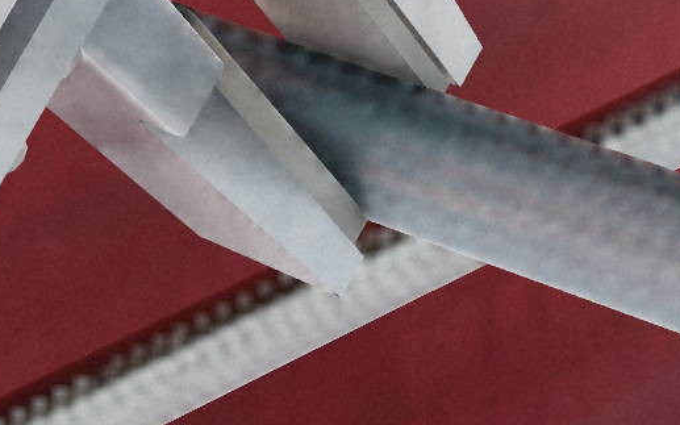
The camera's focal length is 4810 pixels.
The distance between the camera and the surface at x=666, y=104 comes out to 649 mm.
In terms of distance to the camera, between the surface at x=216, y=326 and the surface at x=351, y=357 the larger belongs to the surface at x=351, y=357.
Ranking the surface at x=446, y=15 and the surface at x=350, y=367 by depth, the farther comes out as the surface at x=350, y=367.
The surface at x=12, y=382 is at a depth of 835 mm.
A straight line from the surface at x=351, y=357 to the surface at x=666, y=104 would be 235 mm long.
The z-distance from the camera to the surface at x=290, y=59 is 415 mm.
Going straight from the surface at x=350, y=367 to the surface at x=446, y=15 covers 472 mm.
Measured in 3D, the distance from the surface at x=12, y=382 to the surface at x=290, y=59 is 425 mm.
